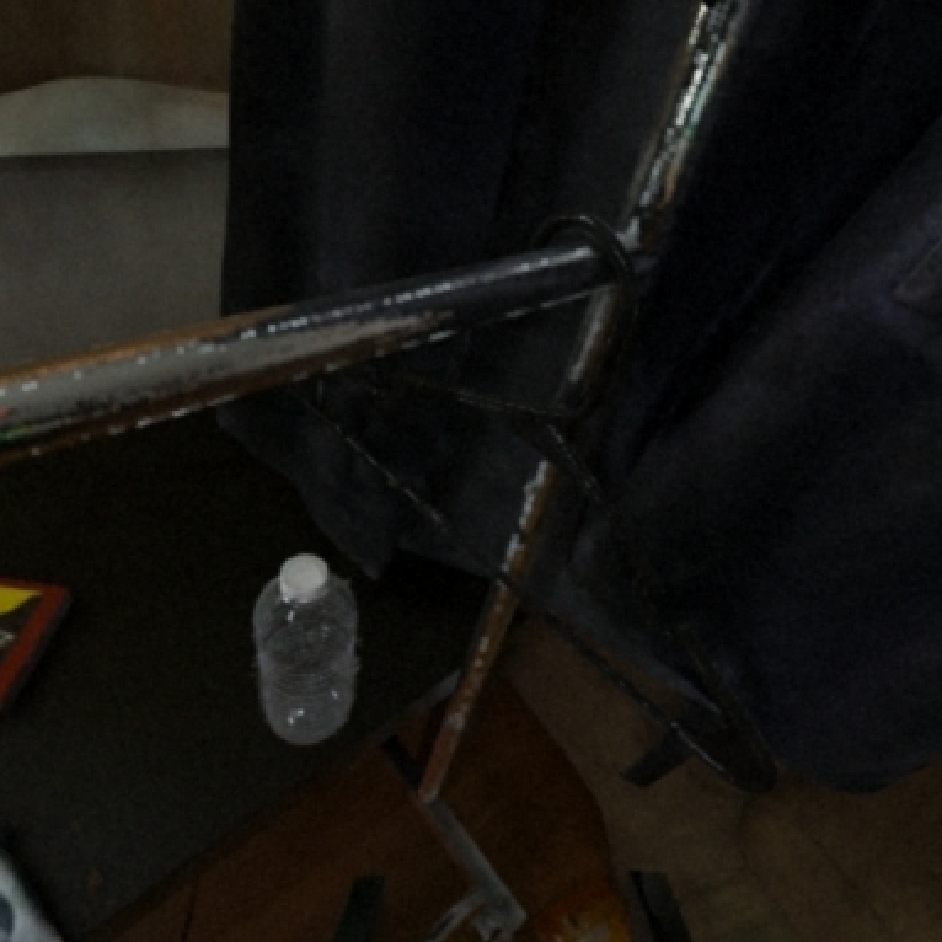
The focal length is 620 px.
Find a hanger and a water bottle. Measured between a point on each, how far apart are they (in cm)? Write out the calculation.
Hanger: at (726, 751), depth ≈ 34.4 cm
Water bottle: at (311, 648), depth ≈ 38.2 cm
Offset in the image plane ≈ 24.7 cm
Depth offset = 38.2 - 34.4 = 3.8 cm
Distance = √(offset in the image plane² + depth offset²) = √(24.7² + 3.8²) = 25.0 cm
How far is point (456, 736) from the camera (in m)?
0.644
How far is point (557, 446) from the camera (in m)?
0.314
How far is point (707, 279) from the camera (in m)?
0.293
